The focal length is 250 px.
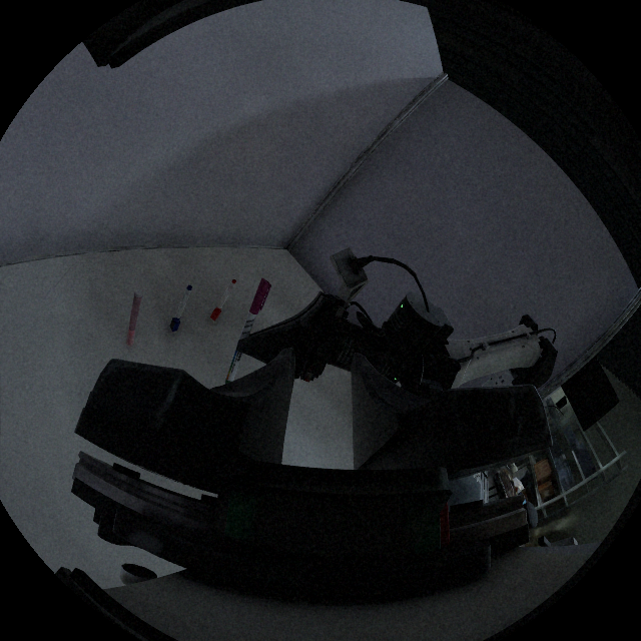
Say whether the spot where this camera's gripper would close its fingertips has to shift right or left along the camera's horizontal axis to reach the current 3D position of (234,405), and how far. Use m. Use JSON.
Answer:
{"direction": "left", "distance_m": 0.022}

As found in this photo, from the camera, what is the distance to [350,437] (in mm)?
513

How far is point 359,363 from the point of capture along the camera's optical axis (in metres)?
0.12

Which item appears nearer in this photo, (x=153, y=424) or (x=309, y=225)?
(x=153, y=424)

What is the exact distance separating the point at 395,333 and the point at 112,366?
266mm

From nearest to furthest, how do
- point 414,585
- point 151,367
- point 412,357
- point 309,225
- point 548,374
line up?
point 414,585
point 151,367
point 412,357
point 548,374
point 309,225

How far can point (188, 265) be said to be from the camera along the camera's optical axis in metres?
0.53

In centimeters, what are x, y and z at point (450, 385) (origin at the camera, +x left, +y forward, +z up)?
(-18.4, 31.9, -9.2)

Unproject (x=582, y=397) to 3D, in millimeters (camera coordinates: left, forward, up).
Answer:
(-967, 541, -283)

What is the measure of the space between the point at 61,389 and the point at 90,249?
0.33m

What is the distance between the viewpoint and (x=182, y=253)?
1.783ft

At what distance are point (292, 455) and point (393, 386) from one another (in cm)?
38.2

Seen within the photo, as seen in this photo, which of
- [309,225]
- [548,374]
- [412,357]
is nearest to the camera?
[412,357]

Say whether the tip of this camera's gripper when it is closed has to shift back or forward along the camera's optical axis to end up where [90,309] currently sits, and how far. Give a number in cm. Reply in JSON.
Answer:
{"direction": "forward", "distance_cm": 15.9}

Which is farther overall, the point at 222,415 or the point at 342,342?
the point at 342,342

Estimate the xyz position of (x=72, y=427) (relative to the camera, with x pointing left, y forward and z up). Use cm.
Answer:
(31.8, 19.1, -13.7)

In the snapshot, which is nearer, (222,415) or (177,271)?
(222,415)

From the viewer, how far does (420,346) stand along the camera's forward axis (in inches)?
10.51

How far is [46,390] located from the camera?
18.5 centimetres

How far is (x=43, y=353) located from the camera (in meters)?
0.20

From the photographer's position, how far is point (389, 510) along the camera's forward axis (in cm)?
2.3

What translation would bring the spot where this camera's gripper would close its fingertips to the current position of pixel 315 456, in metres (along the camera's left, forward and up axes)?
(0.010, 0.285, -0.236)

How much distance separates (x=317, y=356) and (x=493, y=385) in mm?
375

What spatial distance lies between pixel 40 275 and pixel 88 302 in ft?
0.41

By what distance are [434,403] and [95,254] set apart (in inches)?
23.32

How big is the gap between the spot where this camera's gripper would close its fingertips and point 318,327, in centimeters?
13.1

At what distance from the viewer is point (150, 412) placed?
1.19 inches
